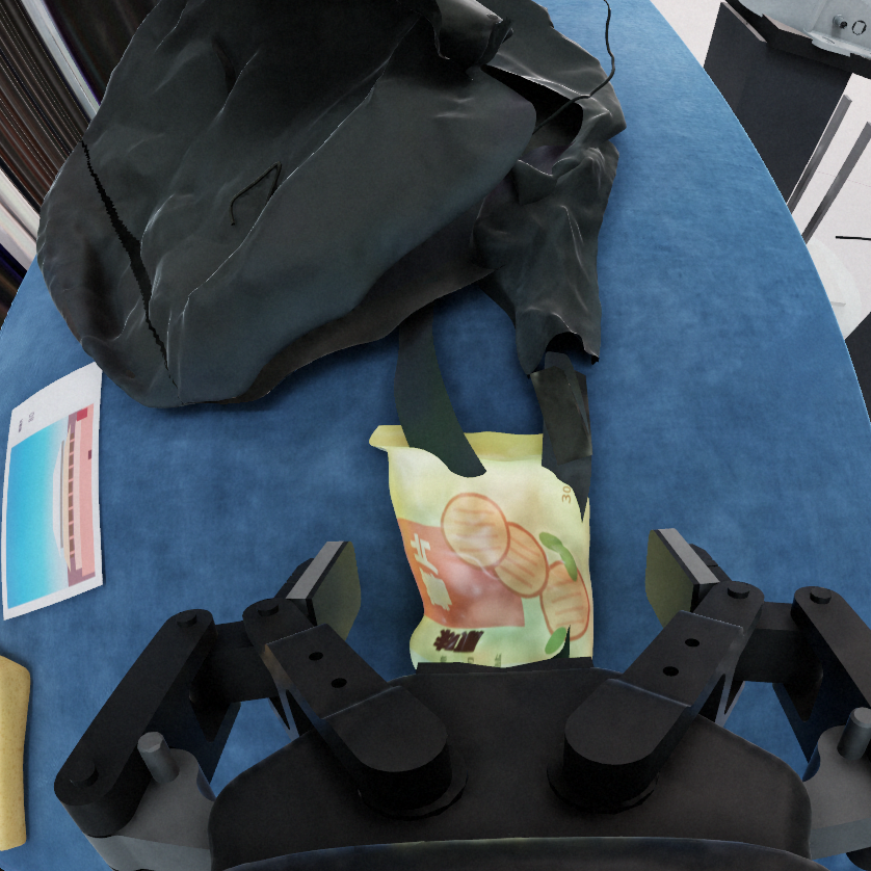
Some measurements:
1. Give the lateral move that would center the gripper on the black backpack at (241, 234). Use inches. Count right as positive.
-4.9
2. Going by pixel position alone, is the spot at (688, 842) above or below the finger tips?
below
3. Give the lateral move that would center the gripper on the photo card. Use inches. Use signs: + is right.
-10.1
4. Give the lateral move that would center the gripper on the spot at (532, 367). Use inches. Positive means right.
0.6
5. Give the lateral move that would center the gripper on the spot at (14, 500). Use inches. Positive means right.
-11.4
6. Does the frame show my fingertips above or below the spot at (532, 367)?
below
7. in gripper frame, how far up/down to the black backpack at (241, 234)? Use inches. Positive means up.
4.8
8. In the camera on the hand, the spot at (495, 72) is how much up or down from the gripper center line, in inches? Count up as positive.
11.1
